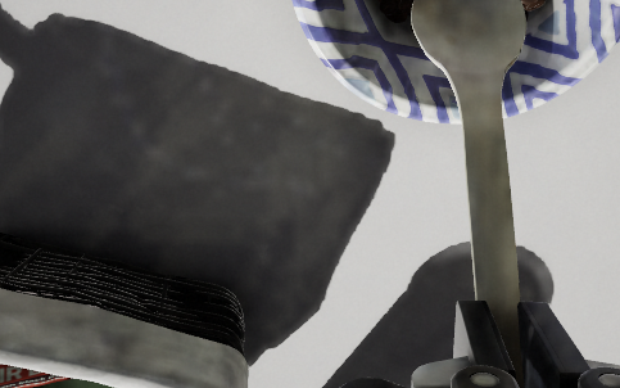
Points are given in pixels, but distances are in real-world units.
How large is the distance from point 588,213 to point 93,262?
0.28 m

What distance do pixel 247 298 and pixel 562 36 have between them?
243 millimetres

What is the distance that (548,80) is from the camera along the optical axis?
0.993 feet

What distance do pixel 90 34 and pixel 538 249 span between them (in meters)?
0.27

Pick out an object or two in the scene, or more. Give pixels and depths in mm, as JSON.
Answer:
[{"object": "spoon", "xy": [484, 31], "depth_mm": 223}]

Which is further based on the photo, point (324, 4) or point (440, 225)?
point (440, 225)

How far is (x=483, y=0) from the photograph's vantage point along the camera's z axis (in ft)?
0.75

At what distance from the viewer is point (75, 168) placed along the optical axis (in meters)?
0.39

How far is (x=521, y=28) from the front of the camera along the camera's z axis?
0.709 feet

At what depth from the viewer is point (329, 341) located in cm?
45.6

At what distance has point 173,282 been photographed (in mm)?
424

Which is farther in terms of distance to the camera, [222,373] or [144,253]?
[144,253]

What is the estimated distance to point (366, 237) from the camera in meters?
0.41

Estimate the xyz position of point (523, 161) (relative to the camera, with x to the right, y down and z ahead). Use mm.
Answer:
(114, -18, 369)

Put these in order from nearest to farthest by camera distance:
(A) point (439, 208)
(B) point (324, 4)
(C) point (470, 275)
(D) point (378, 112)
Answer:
(B) point (324, 4) → (D) point (378, 112) → (A) point (439, 208) → (C) point (470, 275)

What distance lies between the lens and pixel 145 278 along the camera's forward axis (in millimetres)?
421

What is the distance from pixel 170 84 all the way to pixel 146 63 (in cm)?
1.5

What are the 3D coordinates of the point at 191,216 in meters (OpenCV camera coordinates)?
(-0.066, 0.013, 0.405)
